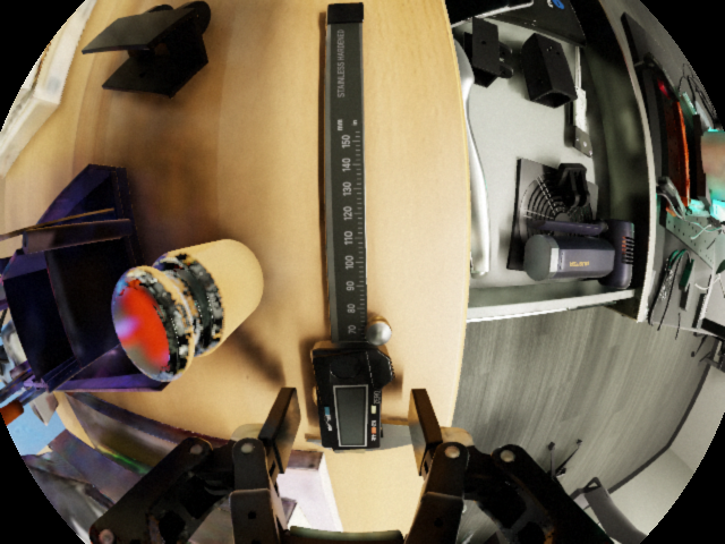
From the lens, the digital caliper near [339, 375] is about 4in away.
The camera sees pixel [397, 319] at a depth of 5in.
The short cylinder near [209, 294] is at a depth of 3in.
The Euclidean distance from the short cylinder near [209, 294] to the digital caliper near [339, 375] measures 3in.
distance from pixel [286, 275] to the small black box near [537, 52] is roughly 13in
The camera depth at the small black box near [537, 52] is 7in.
In this image, the depth of pixel [497, 387] is roughly 47in.
